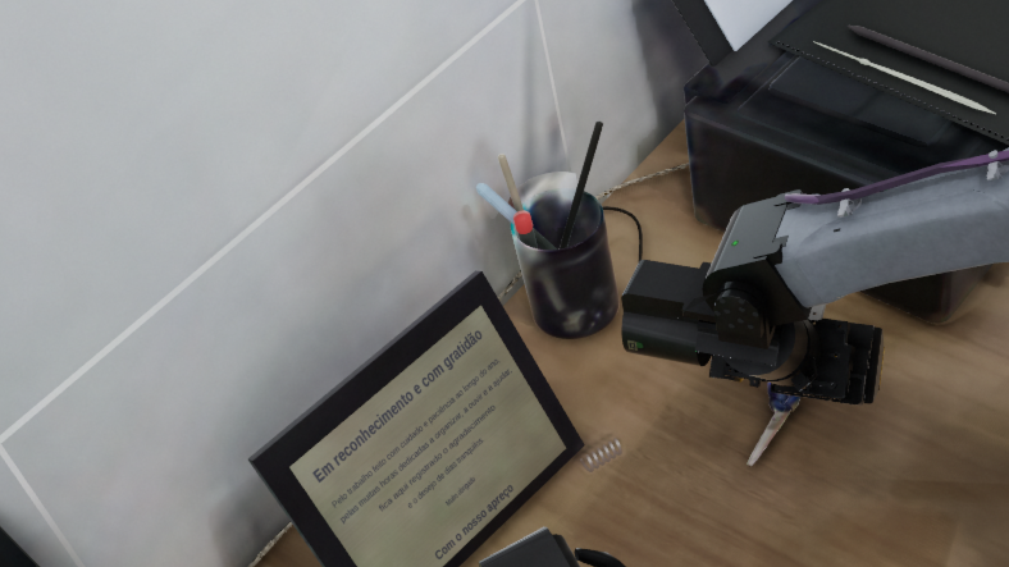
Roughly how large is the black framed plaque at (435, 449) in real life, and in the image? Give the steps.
Actual size ≈ 23.3 cm
Endpoints: (312, 552), (537, 365)
Apparent size = √((537 - 312)² + (552 - 365)²) = 293 px
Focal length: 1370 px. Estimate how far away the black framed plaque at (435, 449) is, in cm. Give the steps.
Depth = focal length × actual size / apparent size = 1370 × 23.3 / 293 = 108.9 cm
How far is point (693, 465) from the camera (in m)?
1.134
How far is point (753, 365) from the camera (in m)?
0.968
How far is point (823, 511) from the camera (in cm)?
108.1
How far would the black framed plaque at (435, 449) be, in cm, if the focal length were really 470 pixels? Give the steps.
Depth = focal length × actual size / apparent size = 470 × 23.3 / 293 = 37.4 cm
